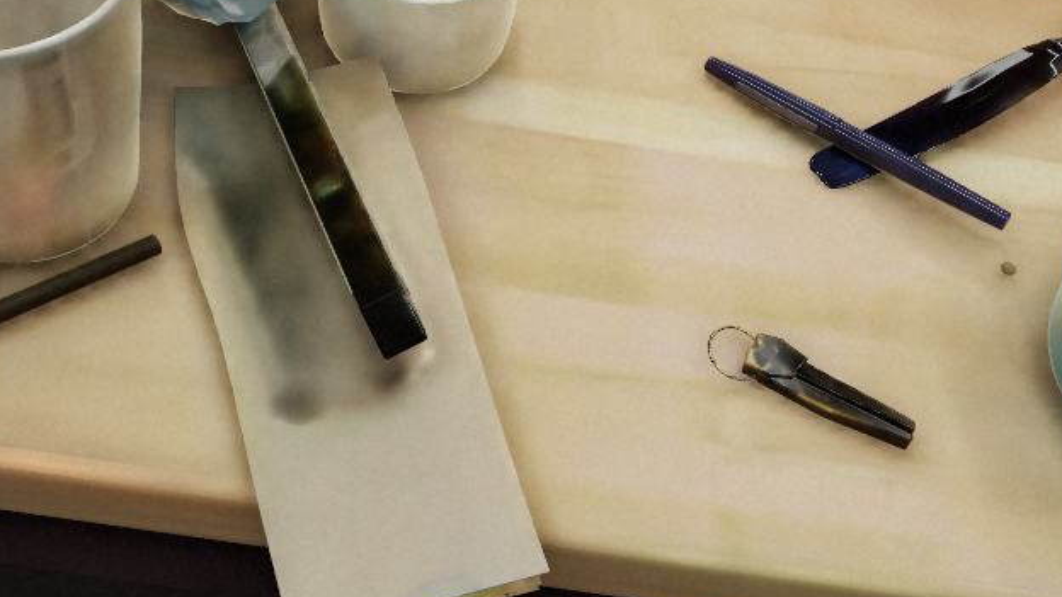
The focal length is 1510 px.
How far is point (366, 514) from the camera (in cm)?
48.7
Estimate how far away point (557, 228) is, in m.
0.58
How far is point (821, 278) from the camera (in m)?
0.58
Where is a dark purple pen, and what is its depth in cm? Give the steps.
Position in the image: (809, 113)
Endpoints: (706, 63), (1009, 221)
Size in pixels = √((1009 - 706)² + (221 - 63)²) = 342 px
True size ≈ 14.0 cm
Depth = focal length · true size / size in pixels = 1510 · 14.0 / 342 = 61.8 cm
